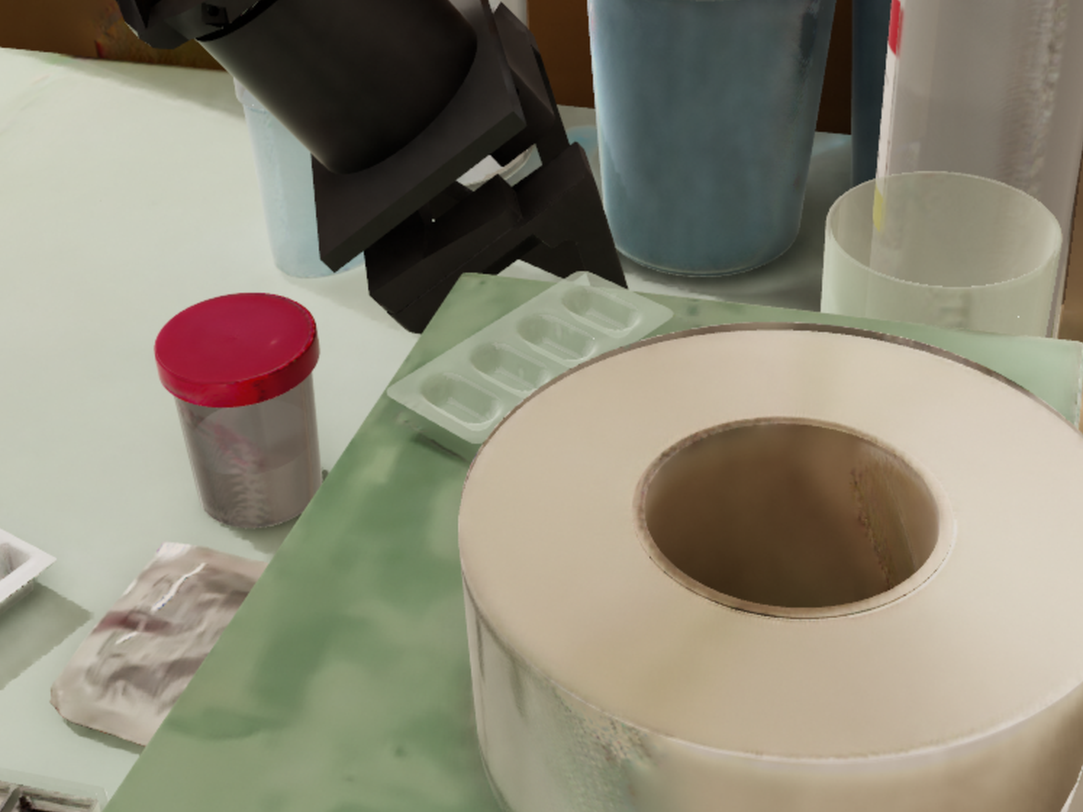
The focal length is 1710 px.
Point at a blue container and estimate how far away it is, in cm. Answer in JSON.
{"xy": [676, 190], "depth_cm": 59.9}
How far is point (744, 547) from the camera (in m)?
0.296
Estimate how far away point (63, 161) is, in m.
0.727
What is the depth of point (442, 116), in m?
0.454
